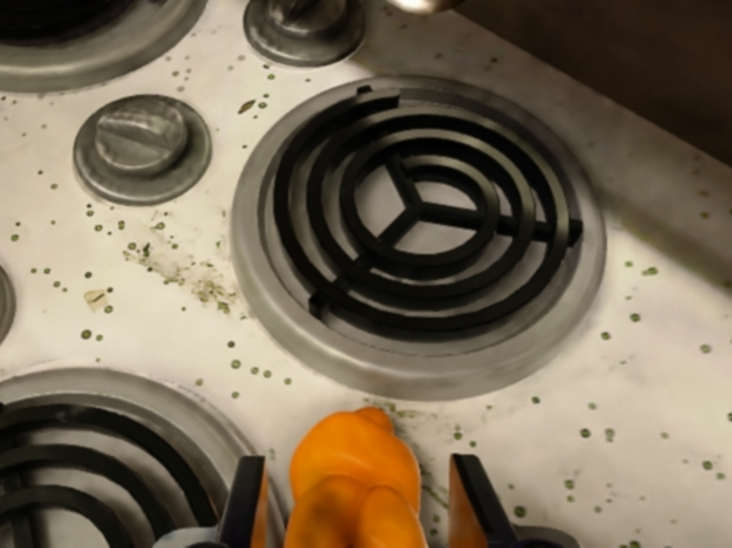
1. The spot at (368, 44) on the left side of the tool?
No.
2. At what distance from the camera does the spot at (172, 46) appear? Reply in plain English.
It's 293 millimeters away.
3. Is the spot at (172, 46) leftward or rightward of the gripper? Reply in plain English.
From what I can see, left.
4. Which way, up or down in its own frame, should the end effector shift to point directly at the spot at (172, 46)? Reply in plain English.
It's up.
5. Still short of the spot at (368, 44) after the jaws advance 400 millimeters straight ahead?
No.
